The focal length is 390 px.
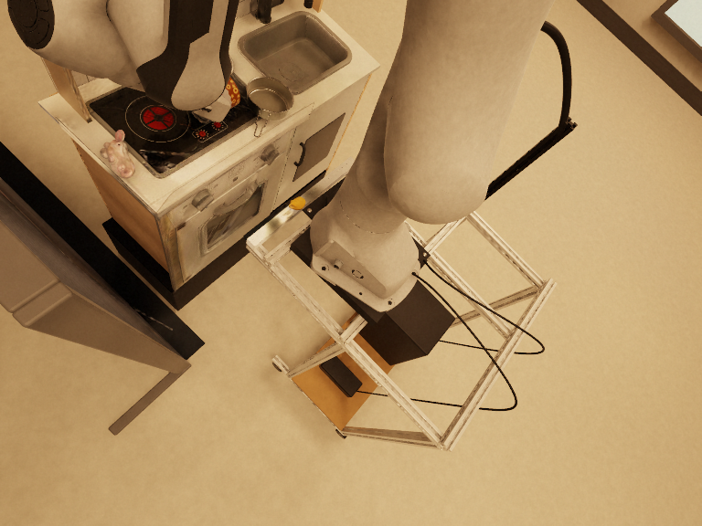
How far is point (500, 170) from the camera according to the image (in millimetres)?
1969

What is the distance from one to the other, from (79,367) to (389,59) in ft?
6.237

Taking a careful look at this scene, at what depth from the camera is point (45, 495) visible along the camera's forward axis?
0.992 meters

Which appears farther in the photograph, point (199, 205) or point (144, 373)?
point (144, 373)

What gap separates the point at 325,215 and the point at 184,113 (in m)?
0.361

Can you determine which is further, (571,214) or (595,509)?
(571,214)

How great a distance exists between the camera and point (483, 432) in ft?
4.700

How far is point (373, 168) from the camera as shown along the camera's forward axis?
492mm

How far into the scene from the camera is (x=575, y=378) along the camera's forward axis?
165.2 centimetres

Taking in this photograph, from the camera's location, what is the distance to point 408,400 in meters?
0.689

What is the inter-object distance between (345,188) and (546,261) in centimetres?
160.5

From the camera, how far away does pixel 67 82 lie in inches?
23.47

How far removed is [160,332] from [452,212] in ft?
3.673

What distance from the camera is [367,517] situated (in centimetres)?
120.9

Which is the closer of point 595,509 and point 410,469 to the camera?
point 410,469

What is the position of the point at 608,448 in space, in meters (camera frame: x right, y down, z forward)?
(1.054, 0.762, 1.578)

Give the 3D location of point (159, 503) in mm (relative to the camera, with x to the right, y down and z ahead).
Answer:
(-527, 662, 1059)
